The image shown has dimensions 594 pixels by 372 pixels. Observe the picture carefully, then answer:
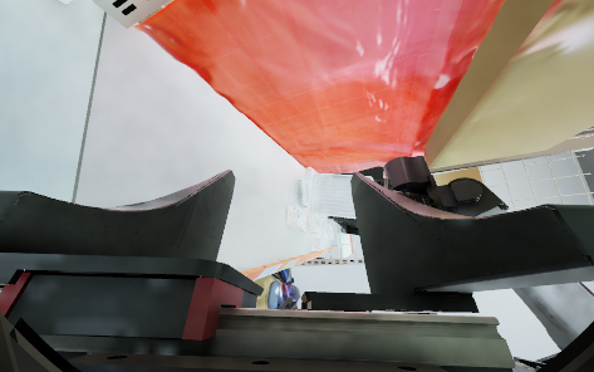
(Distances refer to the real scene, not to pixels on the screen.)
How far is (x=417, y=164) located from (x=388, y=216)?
0.357 metres

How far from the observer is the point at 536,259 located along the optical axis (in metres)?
0.038

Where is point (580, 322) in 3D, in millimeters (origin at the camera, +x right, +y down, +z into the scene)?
(318, 154, 231)

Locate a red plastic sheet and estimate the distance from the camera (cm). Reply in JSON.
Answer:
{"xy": [465, 38], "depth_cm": 22.1}

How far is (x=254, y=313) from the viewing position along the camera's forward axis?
33mm

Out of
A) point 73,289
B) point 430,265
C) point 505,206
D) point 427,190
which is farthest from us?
point 427,190

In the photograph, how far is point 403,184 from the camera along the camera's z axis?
1.245 feet

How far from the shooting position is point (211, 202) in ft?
0.381

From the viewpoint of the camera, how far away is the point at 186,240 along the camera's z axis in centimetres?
9.3

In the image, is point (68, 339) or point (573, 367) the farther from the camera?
point (68, 339)

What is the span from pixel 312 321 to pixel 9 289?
0.148ft

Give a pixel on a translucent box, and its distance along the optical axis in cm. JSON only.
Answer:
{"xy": [297, 218], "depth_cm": 54.1}

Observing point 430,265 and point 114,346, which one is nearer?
point 114,346

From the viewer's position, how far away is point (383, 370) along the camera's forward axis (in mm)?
26

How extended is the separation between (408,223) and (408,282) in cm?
2.3

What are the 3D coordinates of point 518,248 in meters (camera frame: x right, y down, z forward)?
(0.044, 0.013, 0.041)

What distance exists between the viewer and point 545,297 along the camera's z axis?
0.828 ft

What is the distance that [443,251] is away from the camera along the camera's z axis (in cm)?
6.1

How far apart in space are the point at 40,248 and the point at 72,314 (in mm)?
24
